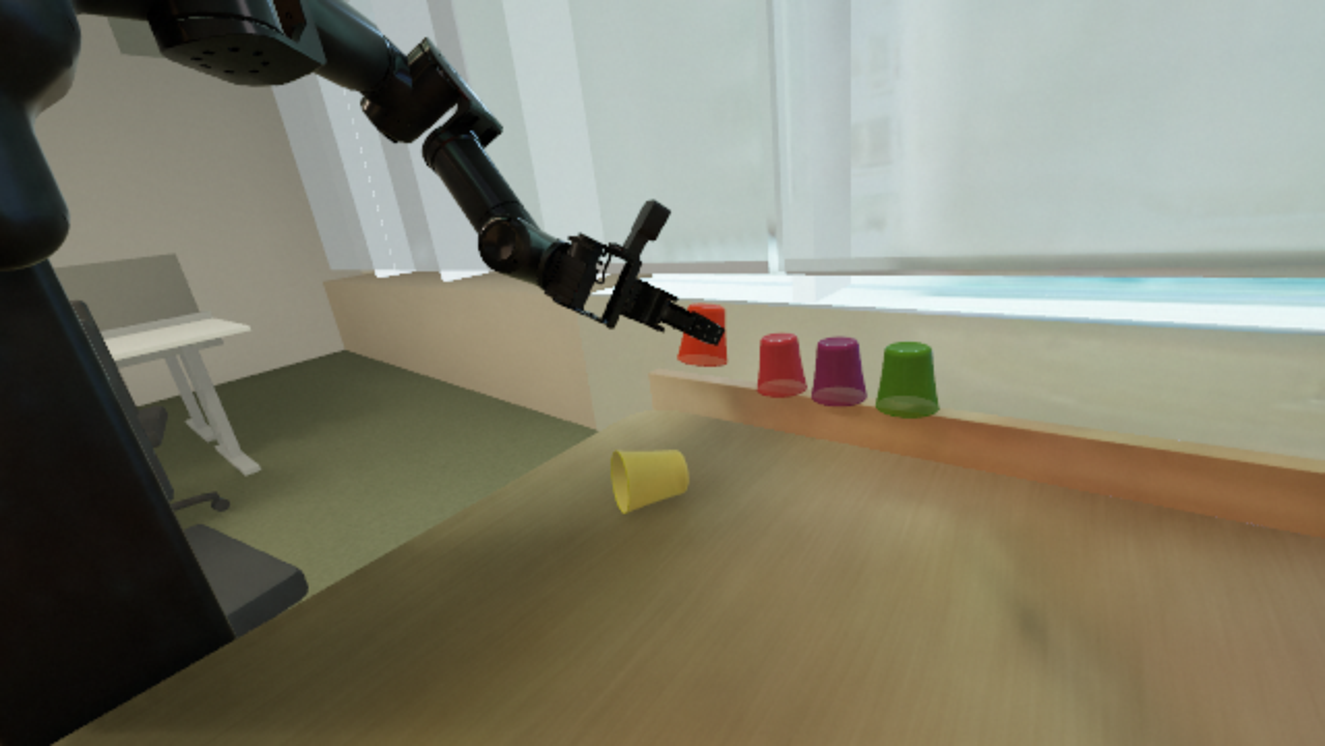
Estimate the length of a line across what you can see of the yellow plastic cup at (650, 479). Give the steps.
Real span ≈ 6.2 cm
Opposite edges: (650, 451), (650, 503)
Span in pixels = 503 - 451 = 52 px
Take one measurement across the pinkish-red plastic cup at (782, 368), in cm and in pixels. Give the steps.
Real span ≈ 9.4 cm
Opposite edges: (782, 334), (782, 397)
Span in pixels = 397 - 334 = 63 px
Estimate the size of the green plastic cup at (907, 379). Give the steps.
Real span ≈ 9.7 cm
Opposite edges: (907, 342), (907, 418)
Span in pixels = 418 - 342 = 76 px
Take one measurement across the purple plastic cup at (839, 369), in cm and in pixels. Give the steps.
Real span ≈ 9.9 cm
Opposite edges: (839, 335), (839, 405)
Span in pixels = 405 - 335 = 70 px
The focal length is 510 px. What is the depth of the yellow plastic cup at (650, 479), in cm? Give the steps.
Distance = focal length · real span / span in pixels = 510 · 6.2 / 52 = 60.8 cm
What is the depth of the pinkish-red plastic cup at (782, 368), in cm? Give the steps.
Distance = focal length · real span / span in pixels = 510 · 9.4 / 63 = 76.1 cm
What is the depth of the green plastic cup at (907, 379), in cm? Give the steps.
Distance = focal length · real span / span in pixels = 510 · 9.7 / 76 = 65.1 cm
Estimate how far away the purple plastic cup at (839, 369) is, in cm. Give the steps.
Distance = focal length · real span / span in pixels = 510 · 9.9 / 70 = 72.1 cm
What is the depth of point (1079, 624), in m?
0.413
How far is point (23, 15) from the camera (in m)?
0.309
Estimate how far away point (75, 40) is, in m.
0.340
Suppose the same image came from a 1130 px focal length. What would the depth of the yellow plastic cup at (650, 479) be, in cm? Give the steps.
Distance = focal length · real span / span in pixels = 1130 · 6.2 / 52 = 134.7 cm
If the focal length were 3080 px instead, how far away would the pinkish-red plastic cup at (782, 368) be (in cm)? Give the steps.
Distance = focal length · real span / span in pixels = 3080 · 9.4 / 63 = 459.6 cm
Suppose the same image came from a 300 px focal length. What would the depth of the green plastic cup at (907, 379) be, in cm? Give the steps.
Distance = focal length · real span / span in pixels = 300 · 9.7 / 76 = 38.3 cm
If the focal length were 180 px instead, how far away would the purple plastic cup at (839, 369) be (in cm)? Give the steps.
Distance = focal length · real span / span in pixels = 180 · 9.9 / 70 = 25.5 cm
